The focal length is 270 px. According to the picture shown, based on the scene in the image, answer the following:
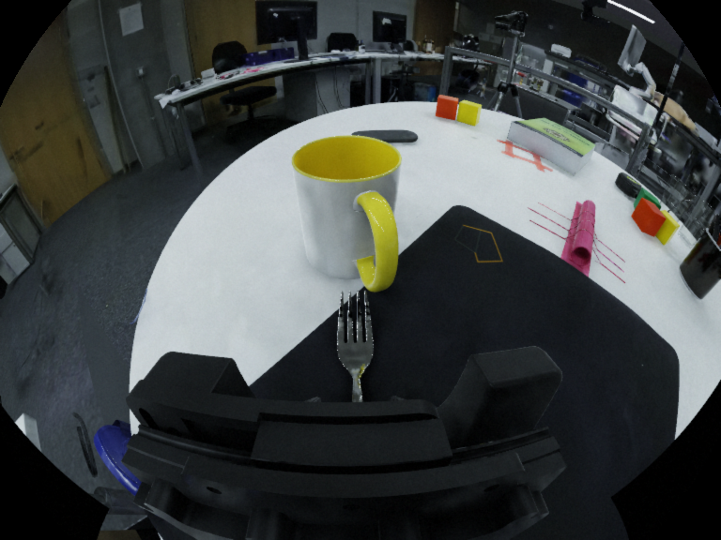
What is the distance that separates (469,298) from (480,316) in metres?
0.019

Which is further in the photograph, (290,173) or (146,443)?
(290,173)

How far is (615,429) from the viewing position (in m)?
0.127

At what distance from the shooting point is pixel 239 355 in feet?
0.604

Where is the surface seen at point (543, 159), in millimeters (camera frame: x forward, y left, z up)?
(453, -385, 233)

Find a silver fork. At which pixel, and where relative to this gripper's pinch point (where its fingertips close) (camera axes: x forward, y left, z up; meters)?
[352,356], offset (0.033, 0.003, 0.019)

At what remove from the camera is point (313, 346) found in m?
0.190

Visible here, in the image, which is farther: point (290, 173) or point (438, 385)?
point (290, 173)

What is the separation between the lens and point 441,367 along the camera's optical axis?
0.589ft

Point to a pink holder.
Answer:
(581, 259)

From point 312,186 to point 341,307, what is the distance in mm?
88

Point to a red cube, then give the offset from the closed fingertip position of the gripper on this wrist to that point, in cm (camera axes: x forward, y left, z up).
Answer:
[646,210], offset (14.9, -53.8, 19.1)

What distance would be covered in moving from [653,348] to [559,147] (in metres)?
0.430

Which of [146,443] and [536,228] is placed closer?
[146,443]

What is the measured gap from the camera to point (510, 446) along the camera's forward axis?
0.118 ft

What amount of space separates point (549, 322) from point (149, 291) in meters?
0.386

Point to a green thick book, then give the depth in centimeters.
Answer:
(552,149), 43.3 centimeters

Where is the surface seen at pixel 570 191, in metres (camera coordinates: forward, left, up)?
(0.371, -0.374, 0.140)

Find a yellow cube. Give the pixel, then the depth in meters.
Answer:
(472, 111), 0.519 meters

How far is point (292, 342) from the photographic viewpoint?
194mm

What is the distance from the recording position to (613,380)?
156 millimetres

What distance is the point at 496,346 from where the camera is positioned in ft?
0.621
